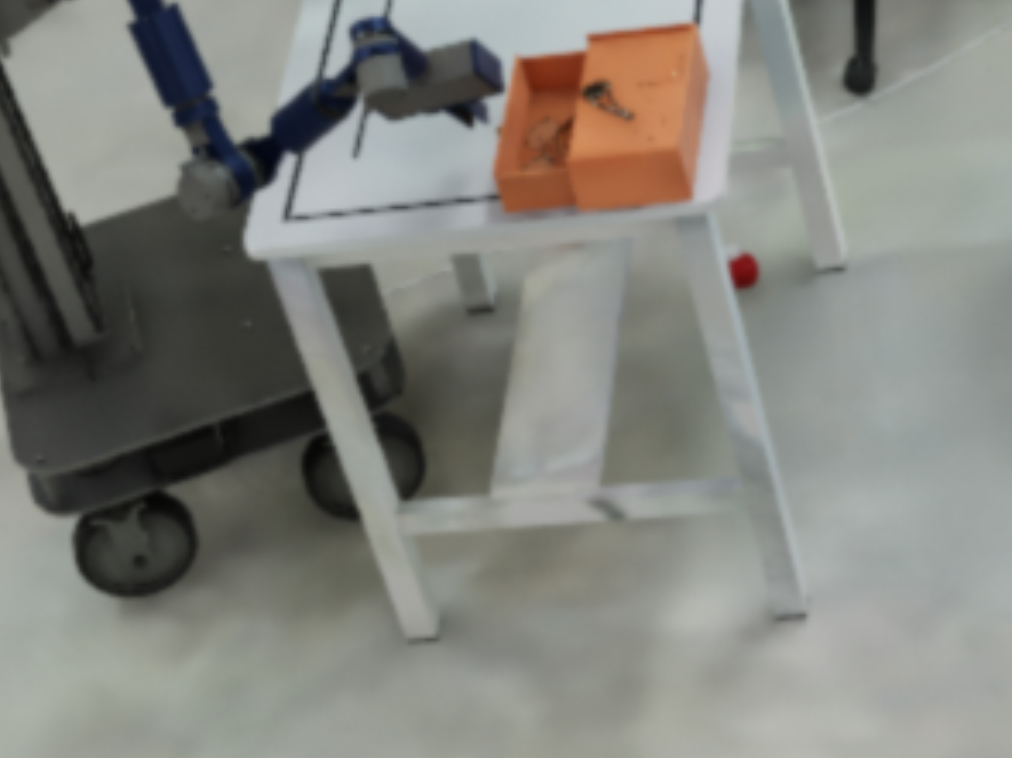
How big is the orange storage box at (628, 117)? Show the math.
True size ≈ 25.6 cm
Edges: (497, 130), (703, 110)
Apparent size = √((703 - 497)² + (130 - 110)²) = 207 px
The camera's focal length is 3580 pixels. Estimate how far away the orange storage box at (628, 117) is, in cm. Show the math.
Depth = focal length · true size / apparent size = 3580 · 25.6 / 207 = 442.7 cm
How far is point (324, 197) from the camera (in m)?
4.532
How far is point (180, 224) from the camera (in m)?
5.253
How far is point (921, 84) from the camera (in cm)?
567.6
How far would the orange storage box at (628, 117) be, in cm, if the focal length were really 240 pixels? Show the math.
Depth = focal length · true size / apparent size = 240 · 25.6 / 207 = 29.7 cm
